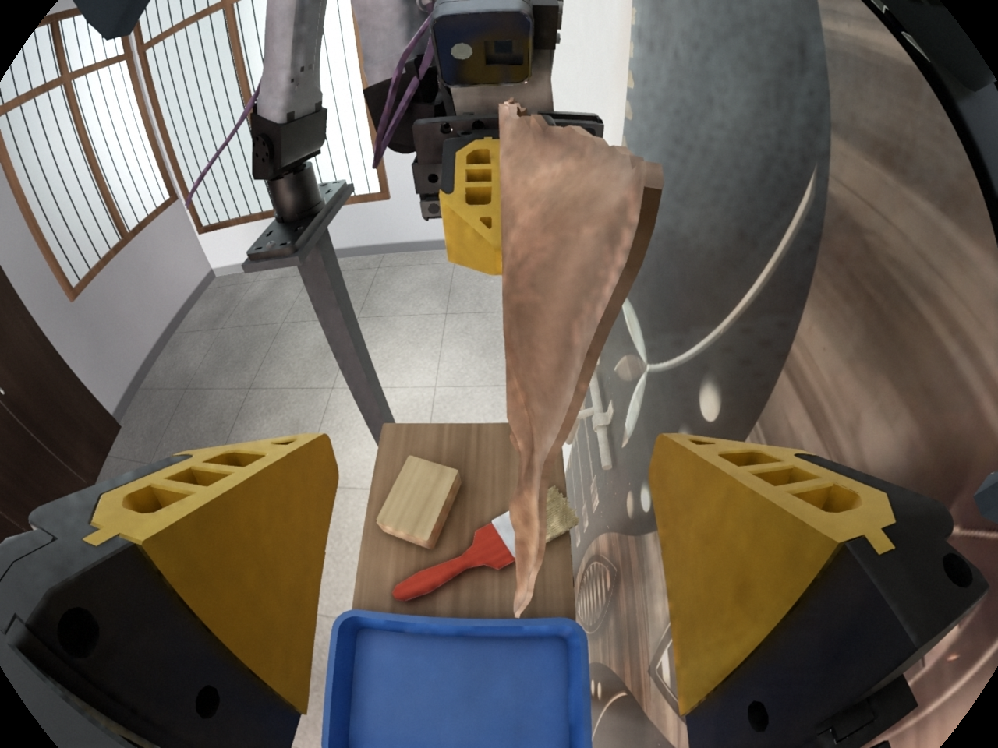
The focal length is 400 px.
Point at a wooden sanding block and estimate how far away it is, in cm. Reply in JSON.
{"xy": [418, 522], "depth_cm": 37.9}
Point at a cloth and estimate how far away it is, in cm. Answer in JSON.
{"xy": [559, 304], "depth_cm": 4.0}
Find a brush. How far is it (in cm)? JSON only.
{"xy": [490, 552], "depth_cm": 37.3}
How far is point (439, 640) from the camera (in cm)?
32.2
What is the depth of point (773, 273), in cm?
19.7
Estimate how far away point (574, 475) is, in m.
1.014
